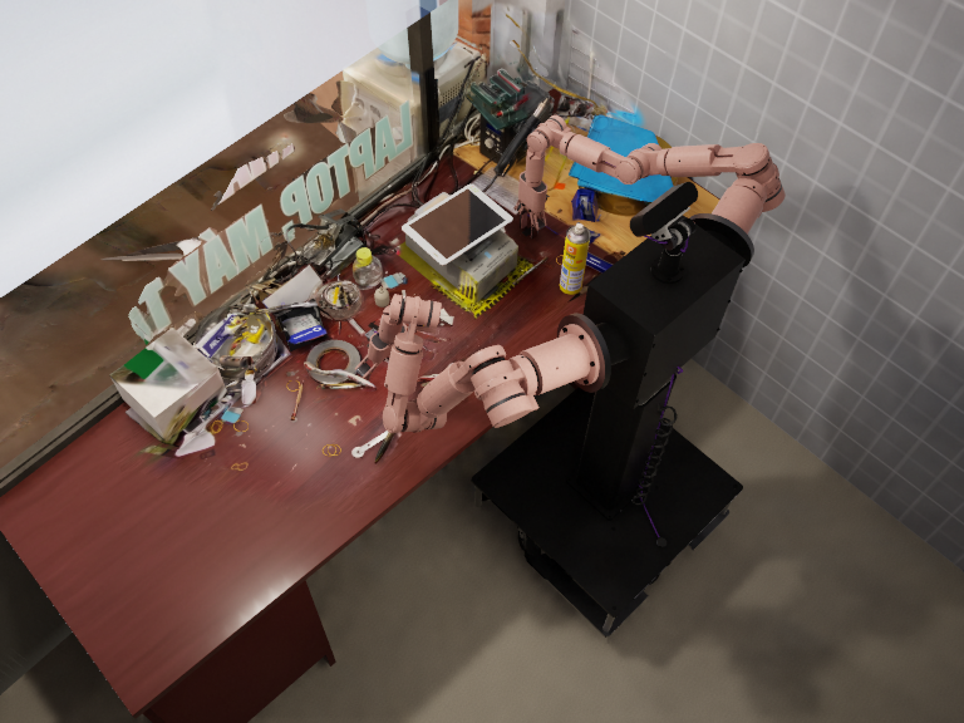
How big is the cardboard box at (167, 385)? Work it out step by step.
Real size ≈ 21.0 cm
Edge pixels: (135, 410), (204, 357)
Apparent size = √((204 - 135)² + (410 - 357)²) = 87 px
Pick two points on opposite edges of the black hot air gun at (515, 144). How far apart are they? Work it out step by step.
Real size ≈ 25.0 cm
Edge pixels: (497, 171), (547, 98)
Apparent size = √((547 - 497)² + (171 - 98)²) = 88 px
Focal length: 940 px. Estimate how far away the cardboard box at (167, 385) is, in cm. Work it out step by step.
Distance from the camera = focal length · real size / apparent size = 940 · 21.0 / 87 = 226.9 cm
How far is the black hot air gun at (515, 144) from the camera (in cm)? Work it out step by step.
Distance from the camera = focal length · real size / apparent size = 940 · 25.0 / 88 = 267.0 cm
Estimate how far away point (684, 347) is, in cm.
204.2
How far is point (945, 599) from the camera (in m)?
2.874
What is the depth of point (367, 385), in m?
2.369
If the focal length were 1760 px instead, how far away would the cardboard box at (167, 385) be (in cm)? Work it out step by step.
Distance from the camera = focal length · real size / apparent size = 1760 · 21.0 / 87 = 424.8 cm
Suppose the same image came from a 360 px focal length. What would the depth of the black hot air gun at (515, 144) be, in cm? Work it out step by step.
Distance from the camera = focal length · real size / apparent size = 360 · 25.0 / 88 = 102.3 cm
